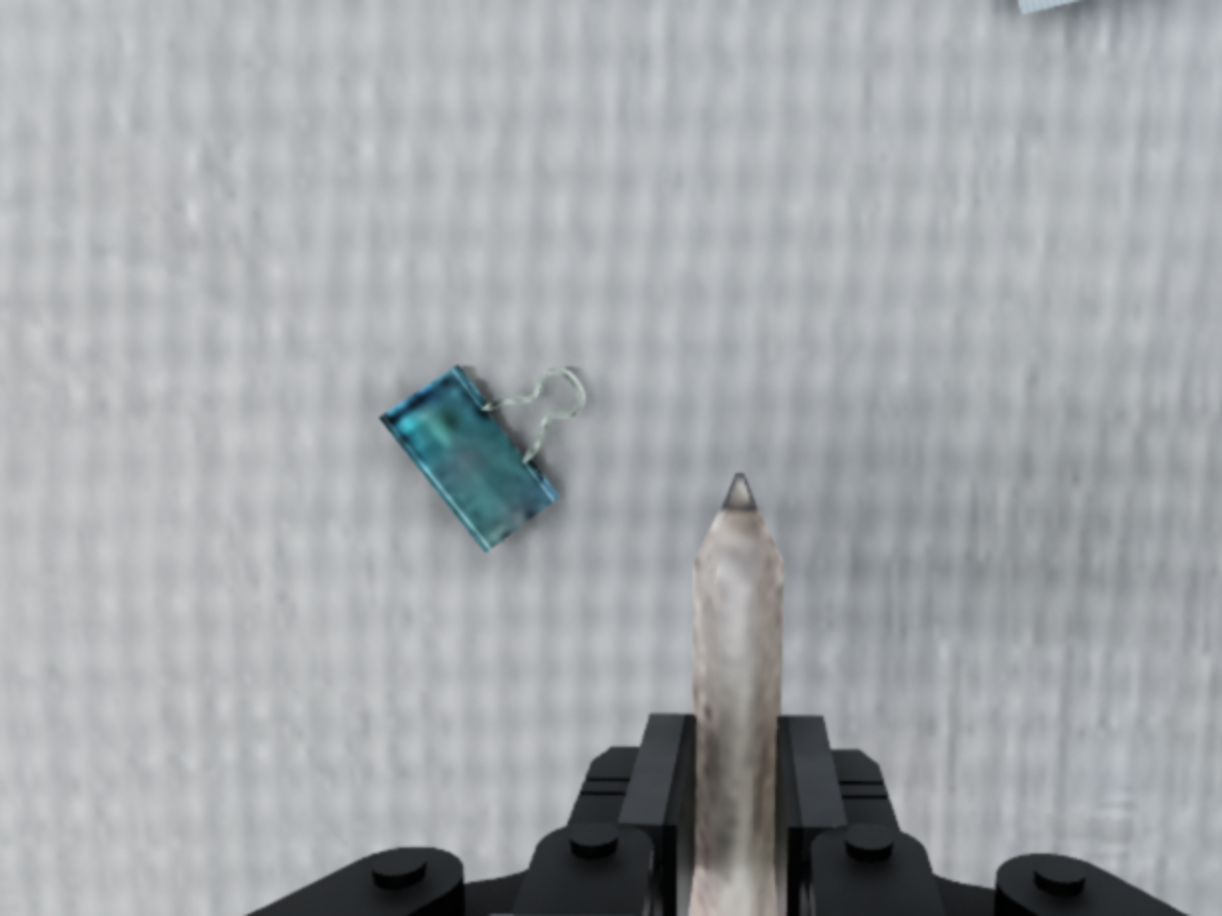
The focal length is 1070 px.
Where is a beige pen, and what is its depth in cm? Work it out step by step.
Location: (727, 884)
Edges: (696, 760), (774, 761)
Size in the image = sqrt((774 - 696)^2 + (761 - 760)^2) = 78 px
Actual size: about 1.1 cm
Depth = focal length * actual size / size in the image = 1070 * 1.1 / 78 = 15.1 cm
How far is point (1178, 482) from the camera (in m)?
0.226
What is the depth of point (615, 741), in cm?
23.3
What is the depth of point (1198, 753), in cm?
23.5
